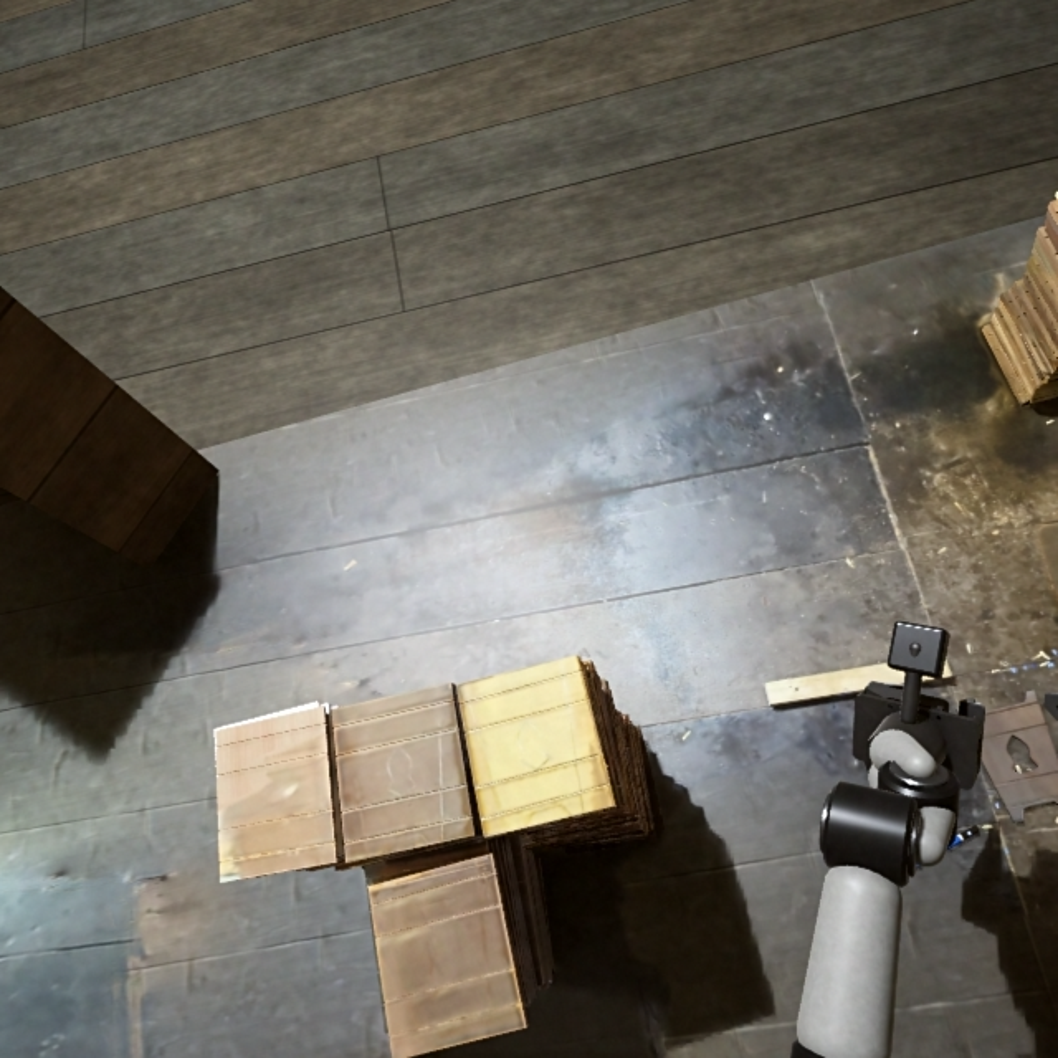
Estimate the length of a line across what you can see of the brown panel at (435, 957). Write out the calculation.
Physical span ≈ 11.6 cm
Opposite edges: (380, 969), (510, 943)
Span in pixels = √((510 − 380)² + (969 − 943)²) = 133 px
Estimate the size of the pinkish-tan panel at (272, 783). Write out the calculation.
Physical span ≈ 13.7 cm
Opposite edges: (267, 719), (279, 872)
Span in pixels = √((279 − 267)² + (872 − 719)²) = 153 px
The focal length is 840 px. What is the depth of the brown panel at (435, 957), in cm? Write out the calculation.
Depth = focal length × physical span ÷ span in pixels = 840 × 11.6 ÷ 133 = 73.3 cm
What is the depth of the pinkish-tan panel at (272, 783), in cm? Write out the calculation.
Depth = focal length × physical span ÷ span in pixels = 840 × 13.7 ÷ 153 = 75.2 cm
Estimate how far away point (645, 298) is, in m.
1.37
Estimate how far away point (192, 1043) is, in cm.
107.1
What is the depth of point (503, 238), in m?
1.48
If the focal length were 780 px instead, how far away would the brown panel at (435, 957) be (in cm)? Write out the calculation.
Depth = focal length × physical span ÷ span in pixels = 780 × 11.6 ÷ 133 = 68.0 cm
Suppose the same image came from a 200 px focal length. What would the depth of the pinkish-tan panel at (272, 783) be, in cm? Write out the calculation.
Depth = focal length × physical span ÷ span in pixels = 200 × 13.7 ÷ 153 = 17.9 cm
